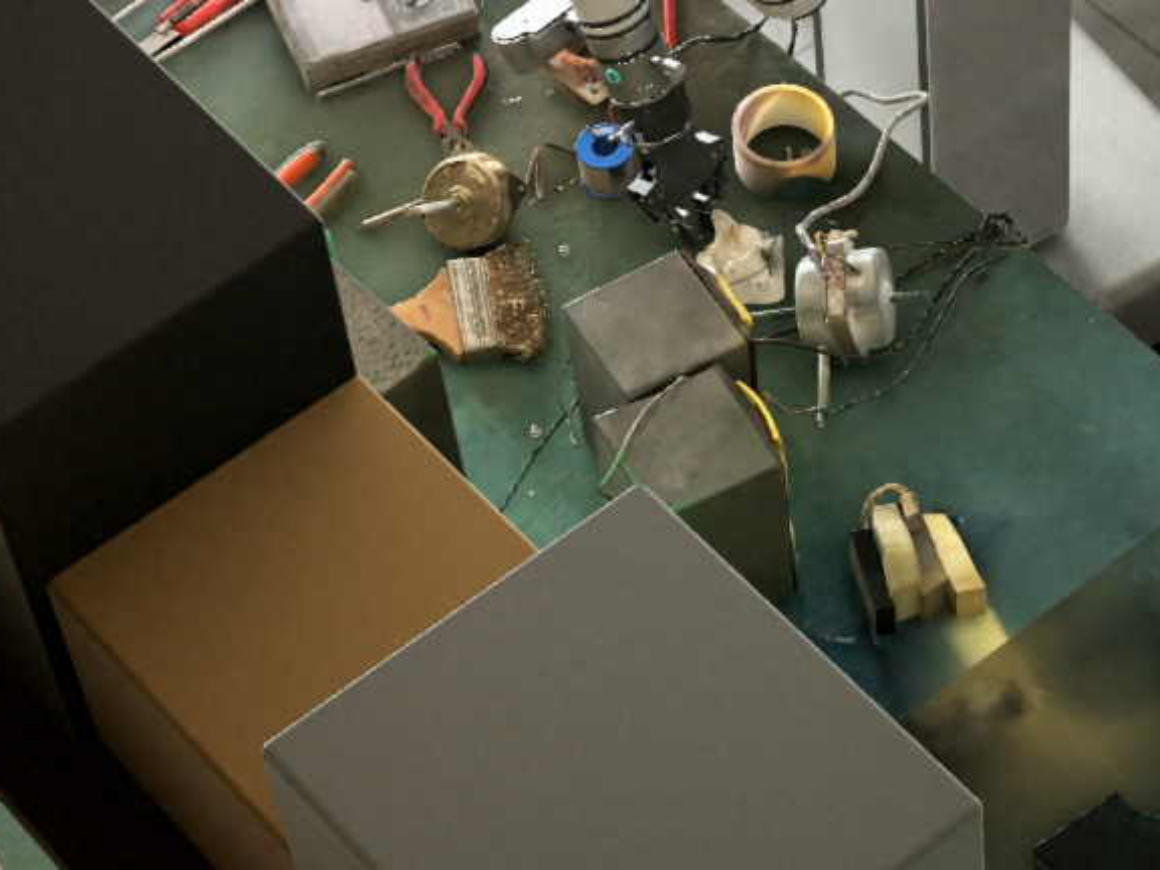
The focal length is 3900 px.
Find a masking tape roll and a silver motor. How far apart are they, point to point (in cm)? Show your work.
Masking tape roll: at (754, 119), depth ~ 323.5 cm
Silver motor: at (862, 321), depth ~ 303.6 cm
Gap in the image plane ~ 19.1 cm
Depth gap = 323.5 - 303.6 = 19.9 cm
Total distance = sqrt(gap in the image plane**2 + depth gap**2) = sqrt(19.1**2 + 19.9**2) = 27.6 cm
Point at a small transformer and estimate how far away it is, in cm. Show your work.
Position in the image: (907, 552)
Edge pixels: (855, 575), (962, 540)
Apparent size = sqrt((962 - 855)**2 + (575 - 540)**2) = 113 px
Real size ~ 8.5 cm
Depth = focal length * real size / apparent size = 3900 * 8.5 / 113 = 293.4 cm
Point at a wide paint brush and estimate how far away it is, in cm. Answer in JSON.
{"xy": [478, 329], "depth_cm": 312.1}
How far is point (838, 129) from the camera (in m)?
3.250
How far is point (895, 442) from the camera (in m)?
3.047
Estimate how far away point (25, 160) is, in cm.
188.0
